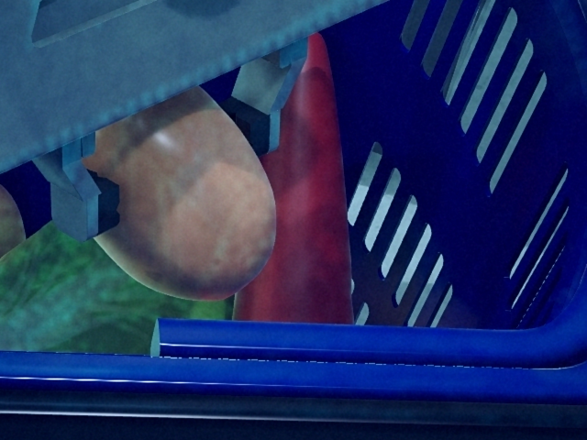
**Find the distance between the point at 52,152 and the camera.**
73.1 centimetres.

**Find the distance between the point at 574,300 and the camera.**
68.4 centimetres.

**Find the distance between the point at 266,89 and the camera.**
79.9 centimetres.

